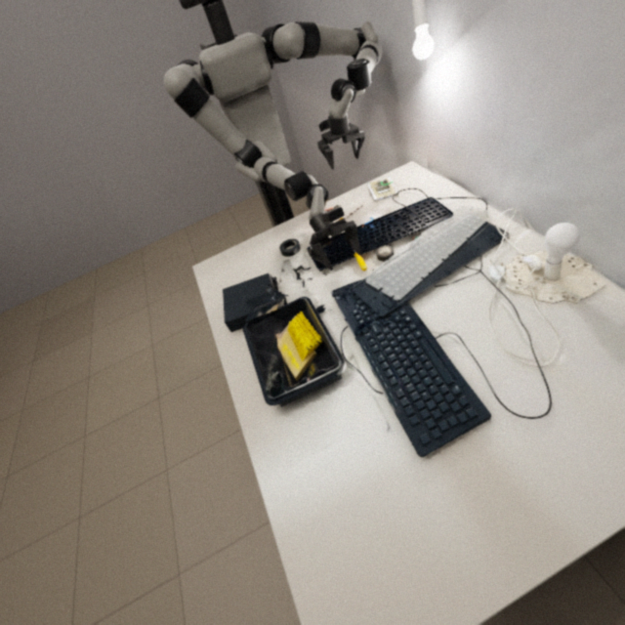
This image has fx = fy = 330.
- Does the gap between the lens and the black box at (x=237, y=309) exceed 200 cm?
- no
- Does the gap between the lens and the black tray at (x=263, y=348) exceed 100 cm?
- no
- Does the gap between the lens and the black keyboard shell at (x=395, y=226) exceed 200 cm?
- no
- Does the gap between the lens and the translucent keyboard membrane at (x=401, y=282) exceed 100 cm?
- no
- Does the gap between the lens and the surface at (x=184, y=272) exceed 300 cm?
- no
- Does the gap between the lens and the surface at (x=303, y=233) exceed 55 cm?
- yes
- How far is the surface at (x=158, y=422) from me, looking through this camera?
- 167 cm
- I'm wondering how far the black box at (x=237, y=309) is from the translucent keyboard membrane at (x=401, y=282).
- 44 cm
